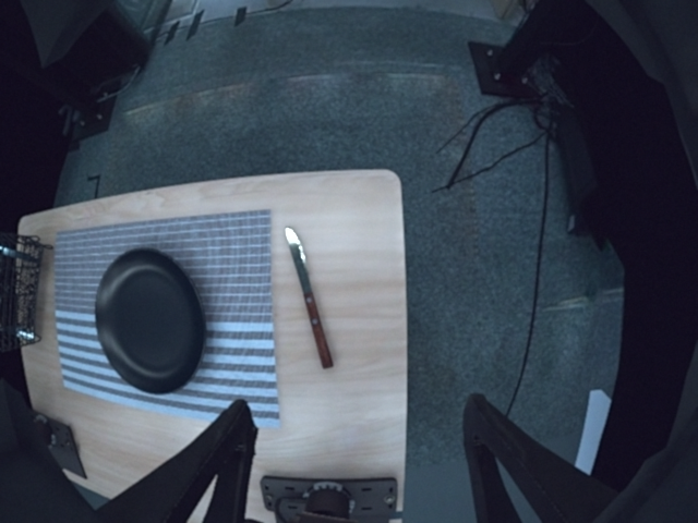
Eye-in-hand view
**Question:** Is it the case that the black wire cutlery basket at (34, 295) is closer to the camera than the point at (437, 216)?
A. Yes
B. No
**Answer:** A.

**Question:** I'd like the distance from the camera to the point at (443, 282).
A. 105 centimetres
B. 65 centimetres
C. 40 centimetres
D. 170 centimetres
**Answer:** A.

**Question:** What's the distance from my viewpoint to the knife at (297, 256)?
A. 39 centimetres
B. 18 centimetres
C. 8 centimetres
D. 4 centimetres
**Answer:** A.

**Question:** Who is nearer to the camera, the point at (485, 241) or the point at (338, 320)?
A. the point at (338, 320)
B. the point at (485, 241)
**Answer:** A.

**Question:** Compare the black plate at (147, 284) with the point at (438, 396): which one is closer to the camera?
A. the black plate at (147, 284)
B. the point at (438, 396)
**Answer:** A.

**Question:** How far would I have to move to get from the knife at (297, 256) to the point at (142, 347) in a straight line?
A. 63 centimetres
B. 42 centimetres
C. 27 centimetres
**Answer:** C.

